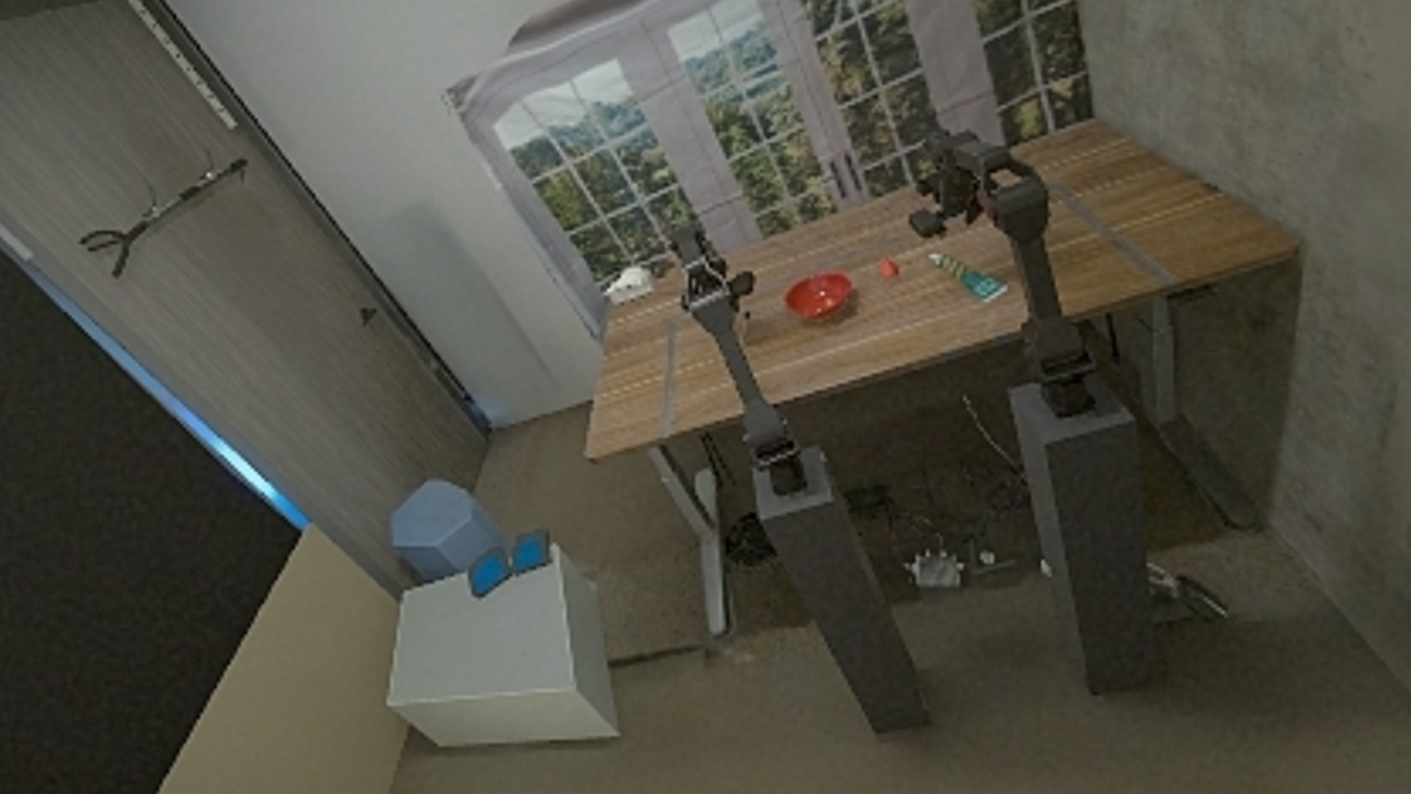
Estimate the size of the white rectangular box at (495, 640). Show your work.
Physical span ≈ 68.0 cm
Opposite edges: (394, 651), (600, 630)
Span in pixels = √((600 − 394)² + (651 − 630)²) = 207 px
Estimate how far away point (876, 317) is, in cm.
153.6
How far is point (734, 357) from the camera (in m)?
1.244
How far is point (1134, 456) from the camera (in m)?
1.112
